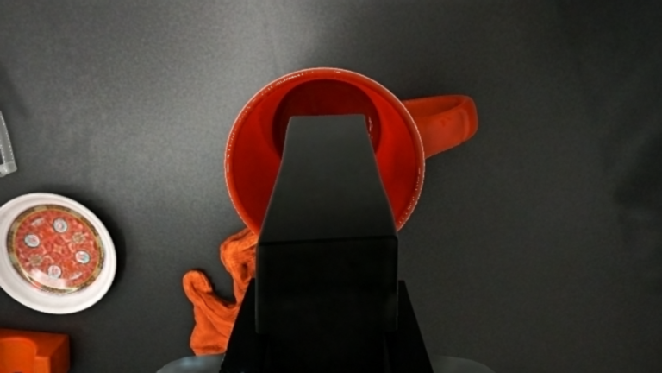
Question: Straight-line distance, the black eraser seen at (298, 248) to the small dish seen at (40, 236)?
Answer: roughly 335mm

Question: please estimate depth for the small dish seen at (40, 236)
Answer: I'd estimate 366mm.

Question: Estimate the distance between the camera and the black eraser seen at (298, 248).
Answer: Looks like 92mm.

